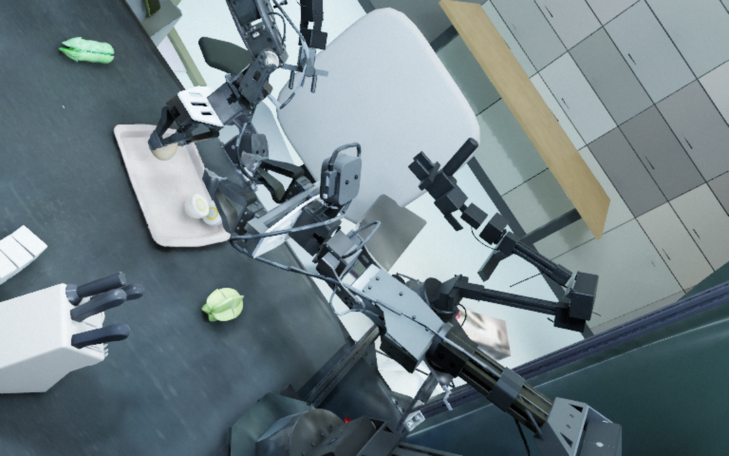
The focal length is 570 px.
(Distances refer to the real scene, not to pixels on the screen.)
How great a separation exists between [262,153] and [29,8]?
456mm

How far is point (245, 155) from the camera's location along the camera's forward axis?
2.333ft

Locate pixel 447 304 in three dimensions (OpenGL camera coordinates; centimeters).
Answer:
(16.8, -15.4, -115.1)

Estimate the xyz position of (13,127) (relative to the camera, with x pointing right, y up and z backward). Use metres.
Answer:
(-0.480, 0.137, -0.780)

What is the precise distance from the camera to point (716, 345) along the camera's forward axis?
69.4 centimetres

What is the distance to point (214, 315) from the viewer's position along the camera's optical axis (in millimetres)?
839

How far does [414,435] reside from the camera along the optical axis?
40.48 inches

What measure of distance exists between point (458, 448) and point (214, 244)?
0.508 m

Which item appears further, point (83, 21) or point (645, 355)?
point (83, 21)

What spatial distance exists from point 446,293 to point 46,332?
76.3 cm

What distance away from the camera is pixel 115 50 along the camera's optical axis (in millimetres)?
995

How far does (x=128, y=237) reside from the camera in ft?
2.724

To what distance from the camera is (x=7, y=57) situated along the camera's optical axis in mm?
827

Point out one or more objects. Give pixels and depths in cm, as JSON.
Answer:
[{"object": "kitchen knife", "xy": [120, 294], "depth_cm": 57.5}, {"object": "small white block", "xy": [30, 244], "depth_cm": 68.0}, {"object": "green pod", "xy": [100, 57], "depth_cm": 93.3}]

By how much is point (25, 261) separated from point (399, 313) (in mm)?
440

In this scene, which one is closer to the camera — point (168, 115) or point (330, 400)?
point (168, 115)

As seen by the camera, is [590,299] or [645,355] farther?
[590,299]

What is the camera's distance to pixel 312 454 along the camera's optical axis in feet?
2.401
